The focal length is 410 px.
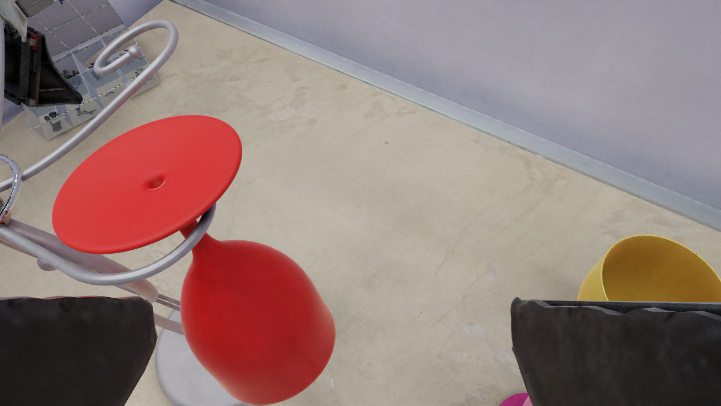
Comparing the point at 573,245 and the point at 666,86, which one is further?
the point at 573,245

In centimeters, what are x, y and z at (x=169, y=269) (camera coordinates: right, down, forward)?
(-24.0, 8.3, 51.8)

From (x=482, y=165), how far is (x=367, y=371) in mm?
297

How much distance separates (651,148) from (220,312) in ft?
1.694

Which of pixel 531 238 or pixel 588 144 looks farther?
pixel 588 144

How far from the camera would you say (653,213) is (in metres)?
0.491

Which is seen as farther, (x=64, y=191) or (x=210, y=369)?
(x=210, y=369)

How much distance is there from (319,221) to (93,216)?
38.0cm

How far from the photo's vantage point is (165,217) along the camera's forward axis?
146 mm

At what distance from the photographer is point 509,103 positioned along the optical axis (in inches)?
22.16

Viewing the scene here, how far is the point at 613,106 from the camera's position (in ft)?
1.559

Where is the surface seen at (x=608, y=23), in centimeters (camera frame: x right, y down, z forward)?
(24.5, -17.8, 40.8)

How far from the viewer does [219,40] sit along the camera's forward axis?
727mm

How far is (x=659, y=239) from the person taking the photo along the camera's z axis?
30.6 cm

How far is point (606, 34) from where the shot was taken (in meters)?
0.418

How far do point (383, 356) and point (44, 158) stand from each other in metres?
0.355

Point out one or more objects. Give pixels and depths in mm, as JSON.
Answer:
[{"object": "silver wine glass rack", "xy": [50, 253], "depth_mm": 161}, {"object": "red wine glass", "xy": [257, 353], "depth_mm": 217}]

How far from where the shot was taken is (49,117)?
66.6 centimetres
